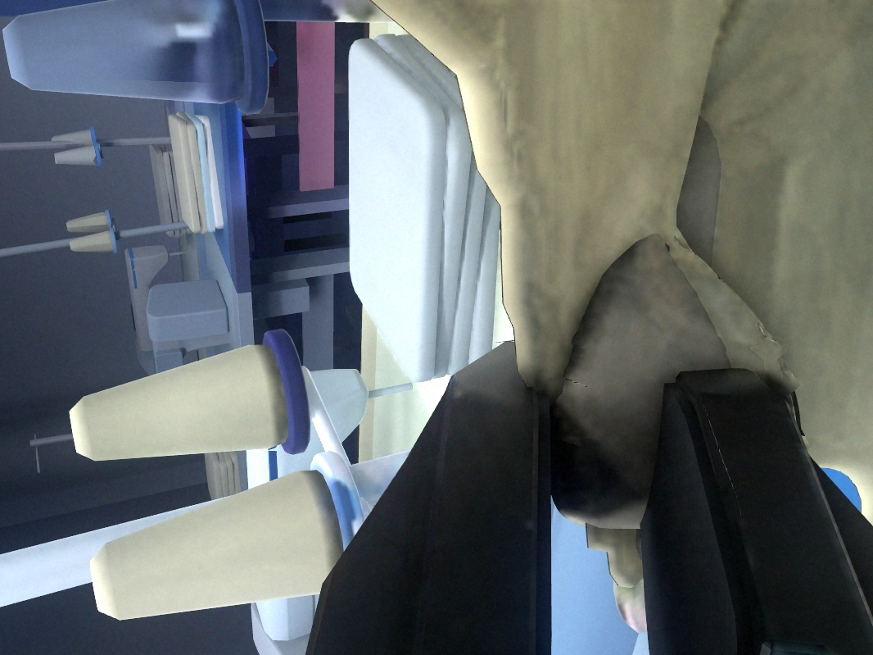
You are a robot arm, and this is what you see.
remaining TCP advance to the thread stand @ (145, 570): 0.227 m
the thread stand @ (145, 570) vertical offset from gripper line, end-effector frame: down 0.273 m
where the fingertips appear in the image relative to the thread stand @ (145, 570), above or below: above
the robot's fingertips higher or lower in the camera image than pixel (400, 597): higher
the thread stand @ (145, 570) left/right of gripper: left
